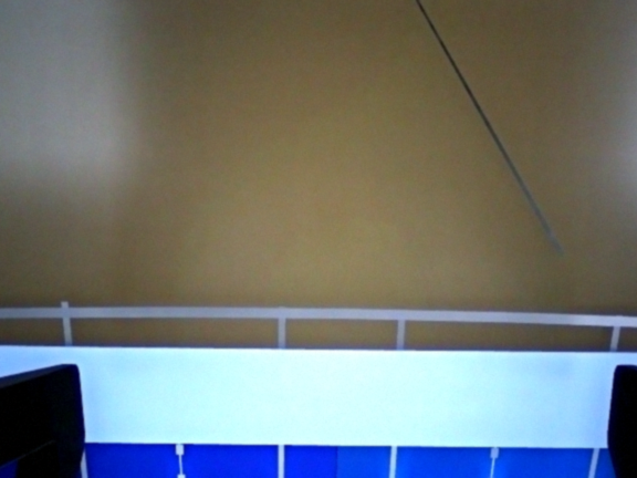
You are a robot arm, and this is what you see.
the thin dark strand near (471, 95) range from camera (meters) = 0.145
the spot at pixel (592, 391) camera depth (meters) = 0.166
distance between the thin dark strand near (471, 95) and the spot at pixel (399, 362) (meters) = 0.047
the spot at pixel (431, 461) / the spot at pixel (41, 411) distance (meters) = 0.074
farther from lens, the spot at pixel (239, 469) or the spot at pixel (41, 411) = spot at pixel (239, 469)
